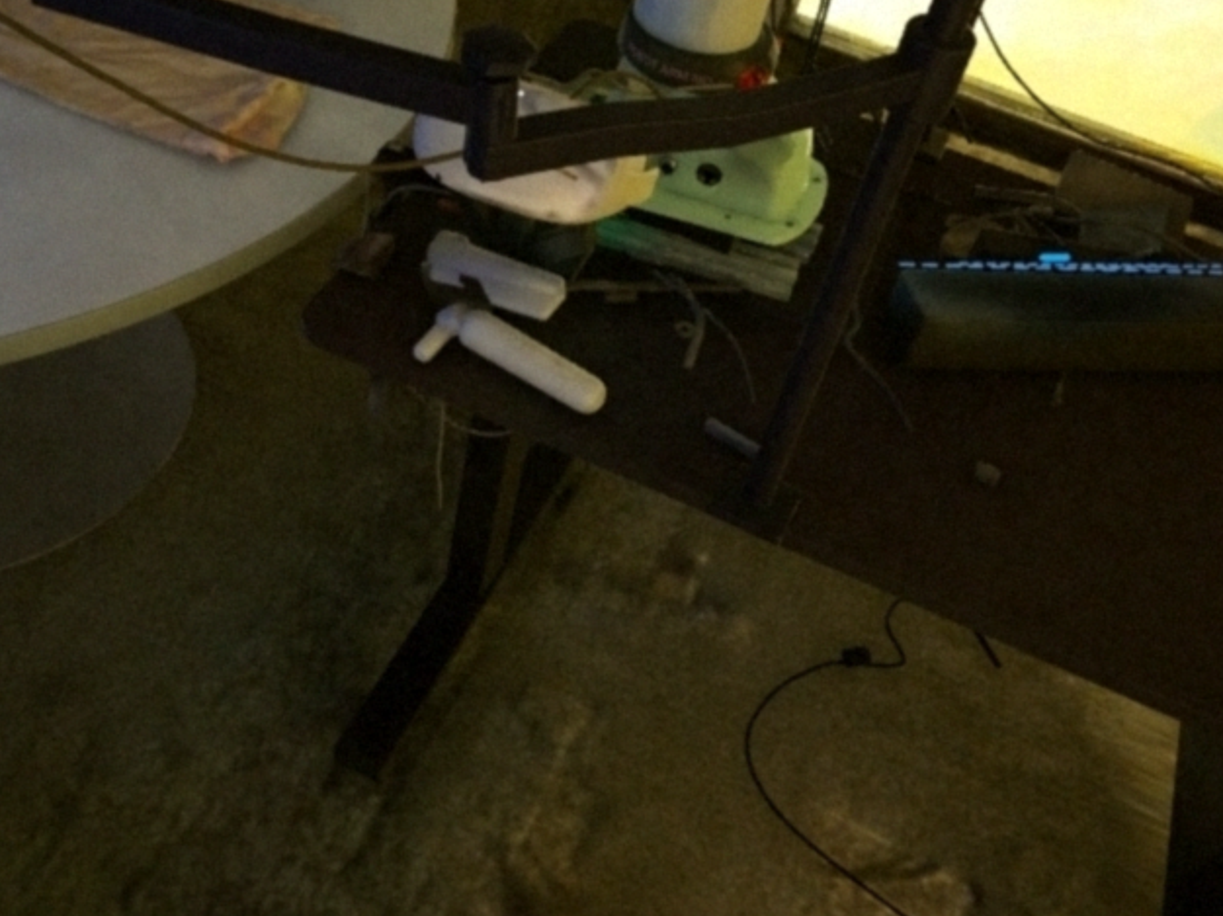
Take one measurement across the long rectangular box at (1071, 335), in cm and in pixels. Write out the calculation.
Physical size ≈ 8.7 cm
Endpoints: (1071, 370), (1073, 273)
Size in the image = √((1073 - 1071)² + (370 - 273)²) = 97 px
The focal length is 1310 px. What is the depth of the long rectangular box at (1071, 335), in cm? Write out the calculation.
Distance from the camera = focal length · physical size / size in the image = 1310 · 8.7 / 97 = 117.5 cm
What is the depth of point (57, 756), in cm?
155.8
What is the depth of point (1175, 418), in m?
1.148
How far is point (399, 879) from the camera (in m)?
1.512
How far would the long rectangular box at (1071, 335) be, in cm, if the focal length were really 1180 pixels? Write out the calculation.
Distance from the camera = focal length · physical size / size in the image = 1180 · 8.7 / 97 = 105.8 cm
